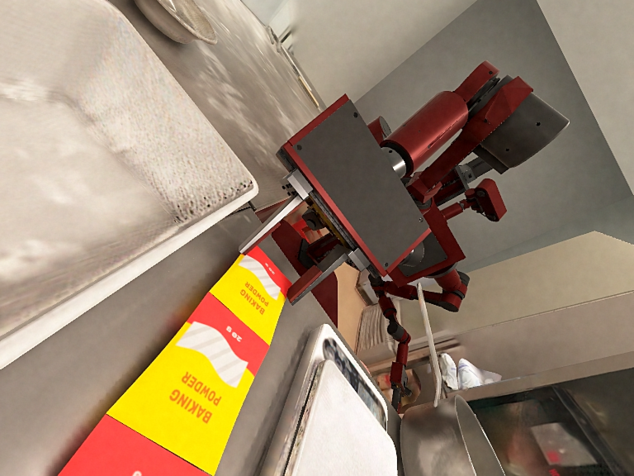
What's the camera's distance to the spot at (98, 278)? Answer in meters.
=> 0.137 m
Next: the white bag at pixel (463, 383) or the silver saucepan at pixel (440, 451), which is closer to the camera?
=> The silver saucepan
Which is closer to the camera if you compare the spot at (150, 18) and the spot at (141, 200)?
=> The spot at (141, 200)
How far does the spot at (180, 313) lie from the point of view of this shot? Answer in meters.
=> 0.167 m
